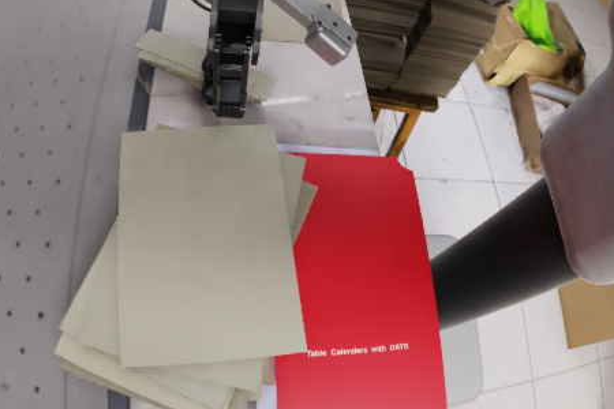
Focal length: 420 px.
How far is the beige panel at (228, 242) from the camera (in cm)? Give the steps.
True size ≈ 15.8 cm
Edge pixels: (117, 250), (290, 239)
Size in the image = sqrt((290 - 117)^2 + (250 - 239)^2) = 173 px
Depth = focal length * true size / size in the image = 420 * 15.8 / 173 = 38.4 cm
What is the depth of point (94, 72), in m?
0.52
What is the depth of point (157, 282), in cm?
35.2
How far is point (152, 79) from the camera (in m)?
0.53
